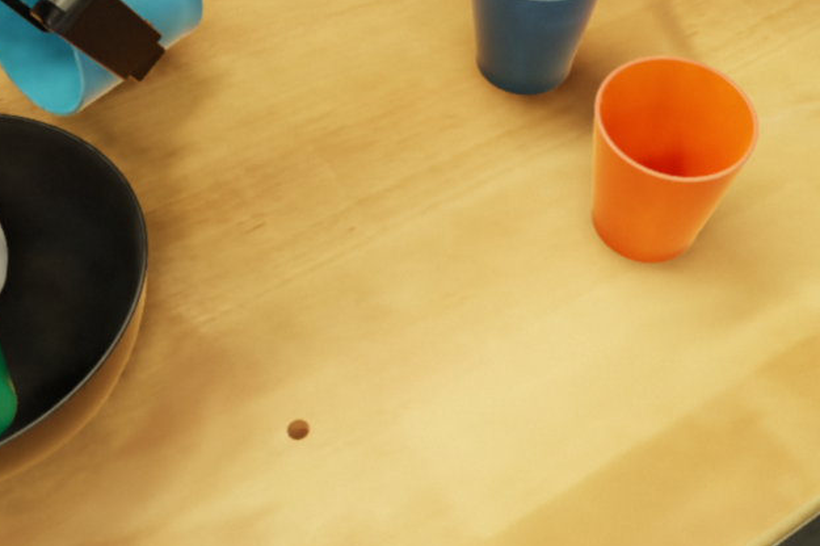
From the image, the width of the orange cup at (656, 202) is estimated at 7.2 centimetres.
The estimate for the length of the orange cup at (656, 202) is 10.3 centimetres.
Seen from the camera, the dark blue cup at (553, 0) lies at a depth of 51.9 centimetres.
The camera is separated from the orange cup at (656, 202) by 47.7 centimetres.
